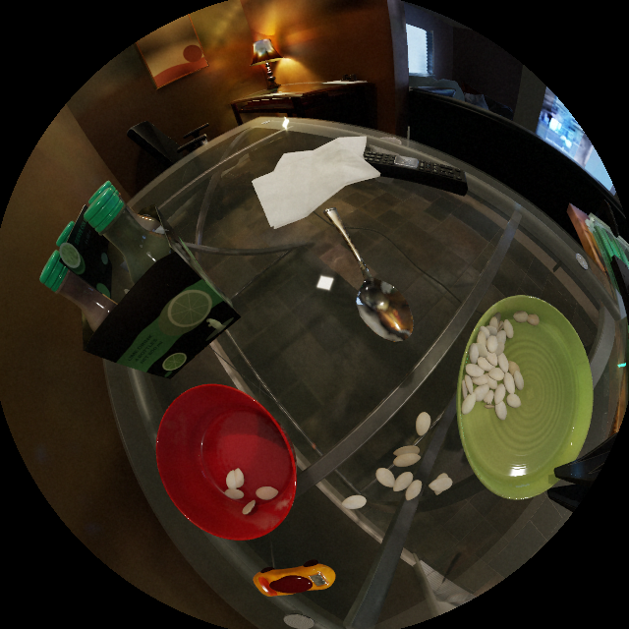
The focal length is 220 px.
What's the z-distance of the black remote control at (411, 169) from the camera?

It's about 0.250 m away.

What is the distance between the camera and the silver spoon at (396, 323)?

Close to 0.175 m.

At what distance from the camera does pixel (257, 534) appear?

The depth is 0.092 m.

